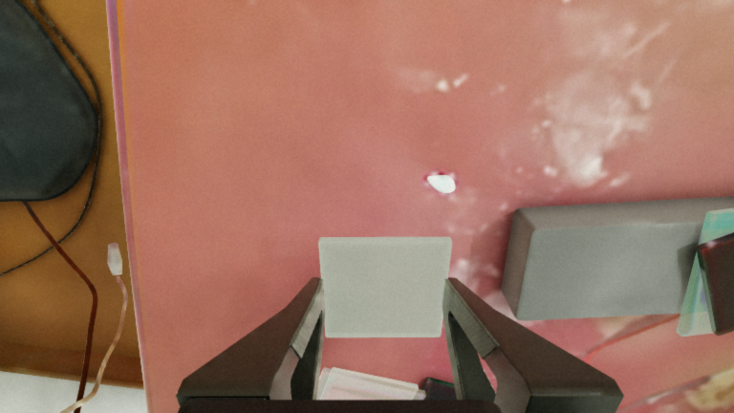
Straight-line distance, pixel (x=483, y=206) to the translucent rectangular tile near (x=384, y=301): 69 millimetres.
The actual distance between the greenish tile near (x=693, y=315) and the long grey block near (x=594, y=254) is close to 63 millimetres.
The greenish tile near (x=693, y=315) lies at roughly 182 millimetres from the camera.
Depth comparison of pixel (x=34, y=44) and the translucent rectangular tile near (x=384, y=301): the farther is pixel (x=34, y=44).
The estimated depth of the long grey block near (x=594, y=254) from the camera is 171 millimetres.
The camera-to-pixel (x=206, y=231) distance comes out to 192 millimetres.
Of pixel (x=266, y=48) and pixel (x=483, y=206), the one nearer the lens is pixel (x=266, y=48).
